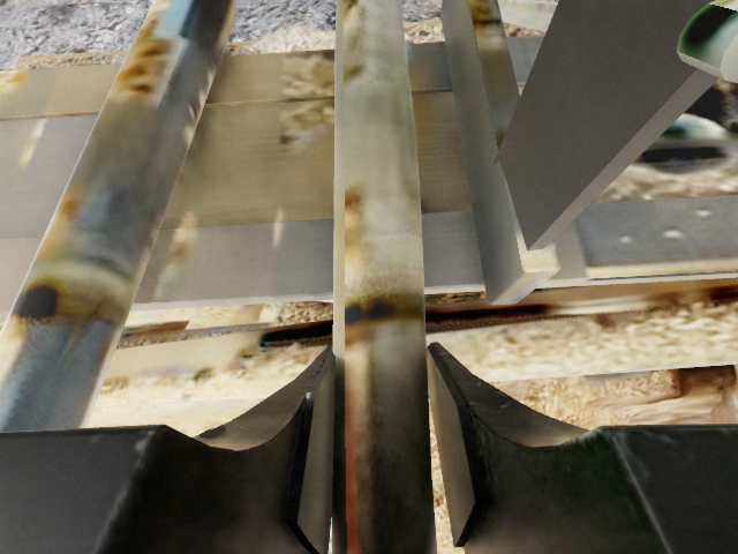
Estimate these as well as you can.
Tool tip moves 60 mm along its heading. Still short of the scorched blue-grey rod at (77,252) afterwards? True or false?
false
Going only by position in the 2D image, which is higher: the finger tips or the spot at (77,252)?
the spot at (77,252)
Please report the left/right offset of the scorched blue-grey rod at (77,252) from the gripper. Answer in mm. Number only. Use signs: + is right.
-116
